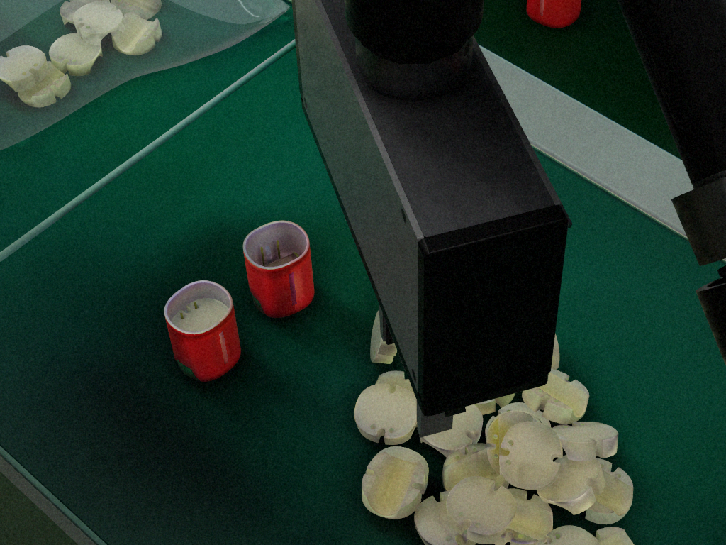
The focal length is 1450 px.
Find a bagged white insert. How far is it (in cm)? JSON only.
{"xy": [16, 69], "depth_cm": 77.2}
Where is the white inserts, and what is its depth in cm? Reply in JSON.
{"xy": [83, 56], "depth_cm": 79.1}
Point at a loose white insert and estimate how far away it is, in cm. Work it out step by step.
Pixel: (487, 509)
Endpoints: (451, 490), (507, 527)
Apparent size = √((507 − 451)² + (527 − 490)²) = 67 px
Actual size ≈ 2.8 cm
Depth = focal length × actual size ÷ apparent size = 1450 × 2.8 ÷ 67 = 60.6 cm
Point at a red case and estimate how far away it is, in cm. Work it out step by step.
Pixel: (276, 279)
Endpoints: (272, 222), (287, 316)
Apparent size = √((287 − 272)² + (316 − 222)²) = 95 px
Actual size ≈ 4.5 cm
Depth = focal length × actual size ÷ apparent size = 1450 × 4.5 ÷ 95 = 68.7 cm
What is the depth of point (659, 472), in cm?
61.6
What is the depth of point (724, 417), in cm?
63.3
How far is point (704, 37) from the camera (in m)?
0.35
